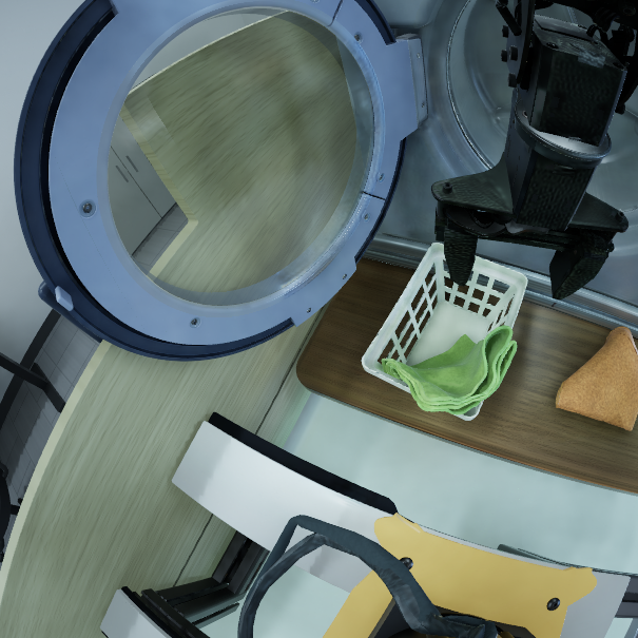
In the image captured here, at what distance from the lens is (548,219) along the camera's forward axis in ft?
0.373

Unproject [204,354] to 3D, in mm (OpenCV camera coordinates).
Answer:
(-73, 23, 199)

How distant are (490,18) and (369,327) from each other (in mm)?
342

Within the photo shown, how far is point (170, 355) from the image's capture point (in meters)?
0.178

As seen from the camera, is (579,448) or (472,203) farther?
(579,448)

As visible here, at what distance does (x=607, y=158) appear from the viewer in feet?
0.733

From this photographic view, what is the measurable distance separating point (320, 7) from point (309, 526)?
0.252m

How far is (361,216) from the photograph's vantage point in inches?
9.04

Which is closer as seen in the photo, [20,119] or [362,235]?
[20,119]

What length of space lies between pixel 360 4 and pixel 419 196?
0.609ft

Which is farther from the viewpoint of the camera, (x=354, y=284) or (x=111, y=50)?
(x=354, y=284)

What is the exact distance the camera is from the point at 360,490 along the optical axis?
18.1 centimetres

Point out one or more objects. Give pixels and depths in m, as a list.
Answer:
- washing machine door (214, 239): 0.159 m
- orange rag (611, 367): 0.218 m
- green rag (475, 371): 0.226 m
- white basket (443, 330): 0.317 m

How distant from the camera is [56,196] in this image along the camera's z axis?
0.090 m

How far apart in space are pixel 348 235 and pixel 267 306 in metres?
0.078

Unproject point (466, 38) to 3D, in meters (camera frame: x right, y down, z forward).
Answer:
(0.139, -0.263, 0.206)

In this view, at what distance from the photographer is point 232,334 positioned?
20.3cm

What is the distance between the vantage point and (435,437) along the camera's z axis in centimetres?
27.3
